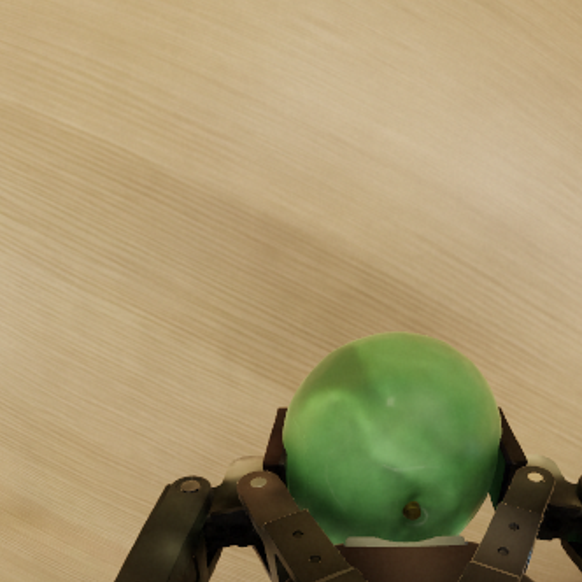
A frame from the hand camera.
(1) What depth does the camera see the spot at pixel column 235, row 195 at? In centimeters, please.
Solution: about 25.6 centimetres
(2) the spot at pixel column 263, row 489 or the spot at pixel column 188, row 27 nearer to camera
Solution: the spot at pixel column 263, row 489
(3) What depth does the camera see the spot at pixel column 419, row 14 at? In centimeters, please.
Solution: about 21.7 centimetres
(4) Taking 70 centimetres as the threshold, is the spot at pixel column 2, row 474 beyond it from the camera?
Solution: no
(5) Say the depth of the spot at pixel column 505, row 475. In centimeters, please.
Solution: about 14.2 centimetres
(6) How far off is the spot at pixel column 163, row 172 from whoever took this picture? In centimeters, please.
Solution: about 25.6 centimetres
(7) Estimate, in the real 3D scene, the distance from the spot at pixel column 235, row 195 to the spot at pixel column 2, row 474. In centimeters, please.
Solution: about 27.6 centimetres
